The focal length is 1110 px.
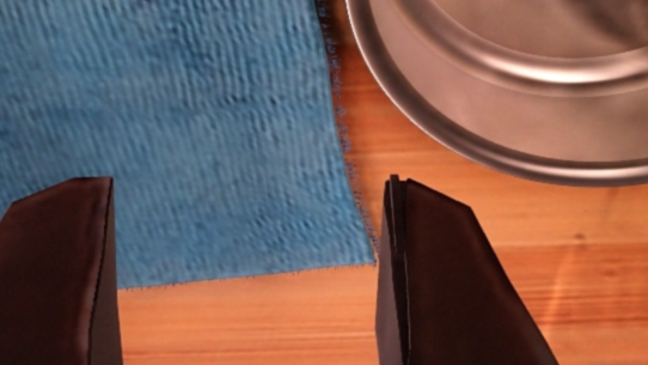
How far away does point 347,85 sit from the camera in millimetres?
238

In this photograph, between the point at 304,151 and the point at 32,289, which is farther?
the point at 304,151

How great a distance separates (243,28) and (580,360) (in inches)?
5.44

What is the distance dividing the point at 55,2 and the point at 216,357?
0.384ft

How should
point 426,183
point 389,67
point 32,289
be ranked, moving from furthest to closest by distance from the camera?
point 426,183
point 389,67
point 32,289

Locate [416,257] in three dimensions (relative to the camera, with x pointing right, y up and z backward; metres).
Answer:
(0.010, -0.008, -0.119)

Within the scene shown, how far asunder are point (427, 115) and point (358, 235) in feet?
0.190

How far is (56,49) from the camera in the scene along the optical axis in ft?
0.737

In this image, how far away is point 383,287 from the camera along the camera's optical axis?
0.132 meters

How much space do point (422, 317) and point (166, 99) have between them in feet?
0.434

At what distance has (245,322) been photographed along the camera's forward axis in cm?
28.8

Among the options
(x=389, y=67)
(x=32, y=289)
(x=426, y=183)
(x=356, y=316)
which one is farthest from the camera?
(x=356, y=316)

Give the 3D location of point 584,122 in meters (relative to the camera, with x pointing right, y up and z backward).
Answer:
(0.053, 0.012, -0.226)

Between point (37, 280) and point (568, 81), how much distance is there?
14.7 centimetres

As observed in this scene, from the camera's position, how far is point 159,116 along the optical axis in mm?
236

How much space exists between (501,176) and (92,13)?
3.91 inches

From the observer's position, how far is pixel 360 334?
291 mm

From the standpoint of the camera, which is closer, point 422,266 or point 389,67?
point 422,266

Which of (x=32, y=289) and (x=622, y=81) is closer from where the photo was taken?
(x=32, y=289)

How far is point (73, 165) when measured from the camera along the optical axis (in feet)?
0.803

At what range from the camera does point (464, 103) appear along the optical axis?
219mm

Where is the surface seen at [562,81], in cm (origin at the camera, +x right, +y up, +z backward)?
(5.0, 2.1, -23.3)

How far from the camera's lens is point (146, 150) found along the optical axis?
0.242 meters
